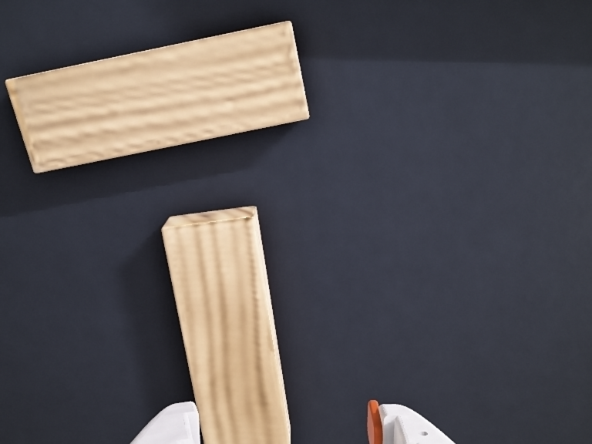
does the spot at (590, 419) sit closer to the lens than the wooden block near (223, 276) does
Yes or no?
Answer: no
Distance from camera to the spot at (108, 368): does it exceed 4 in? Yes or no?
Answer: yes
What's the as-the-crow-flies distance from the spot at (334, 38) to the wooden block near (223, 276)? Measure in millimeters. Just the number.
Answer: 62
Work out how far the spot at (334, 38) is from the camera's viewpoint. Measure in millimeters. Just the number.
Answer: 147
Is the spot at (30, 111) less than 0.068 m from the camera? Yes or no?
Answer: no
